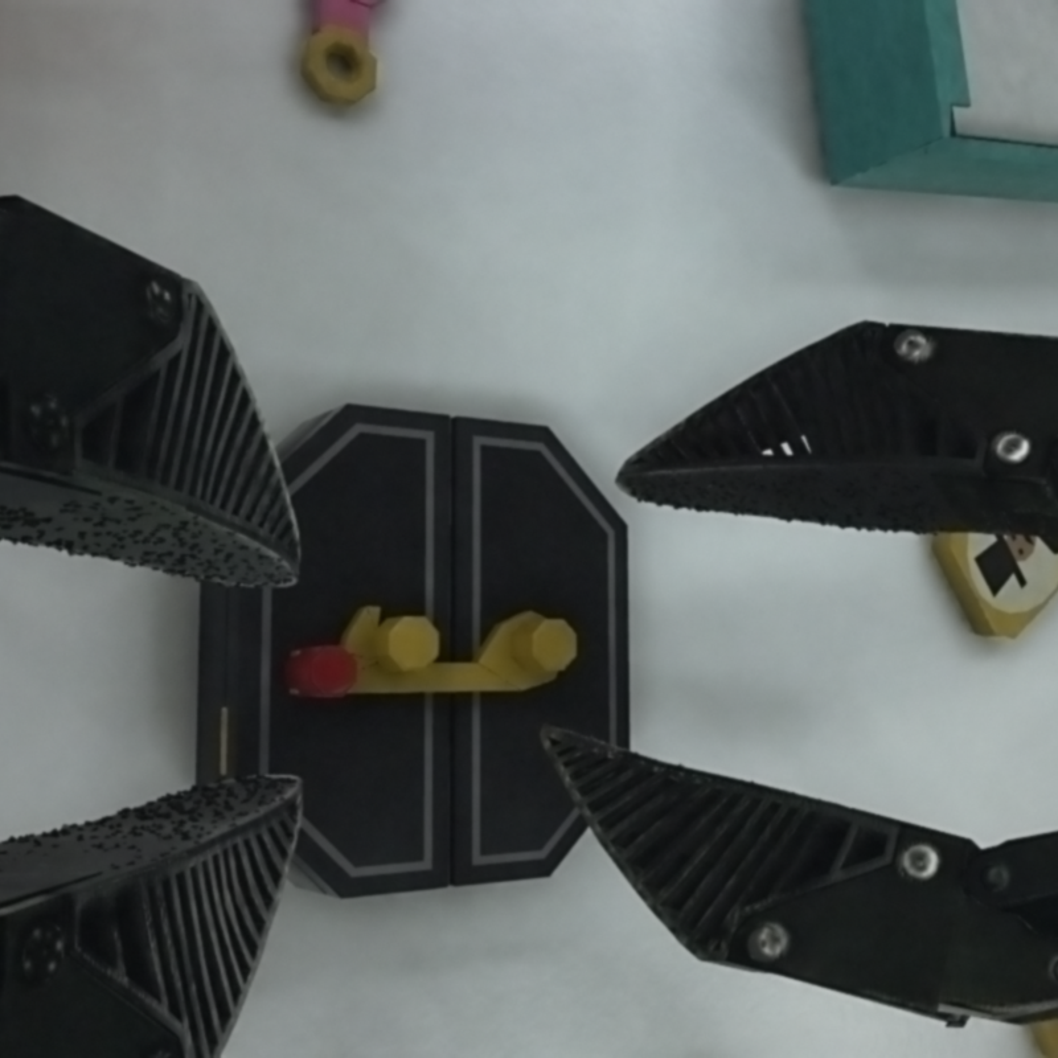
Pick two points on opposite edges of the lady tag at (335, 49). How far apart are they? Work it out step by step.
True size ≈ 1.3 cm
Edge pixels: (301, 45), (372, 54)
Size in the image = sqrt((372 - 301)^2 + (54 - 45)^2) = 72 px
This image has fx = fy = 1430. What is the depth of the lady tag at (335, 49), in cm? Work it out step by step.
Depth = focal length * true size / size in the image = 1430 * 1.3 / 72 = 25.8 cm
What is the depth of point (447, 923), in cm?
27.3
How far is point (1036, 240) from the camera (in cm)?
40.1
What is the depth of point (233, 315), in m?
0.259
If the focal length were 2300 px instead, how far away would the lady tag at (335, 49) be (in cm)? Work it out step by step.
Depth = focal length * true size / size in the image = 2300 * 1.3 / 72 = 41.5 cm
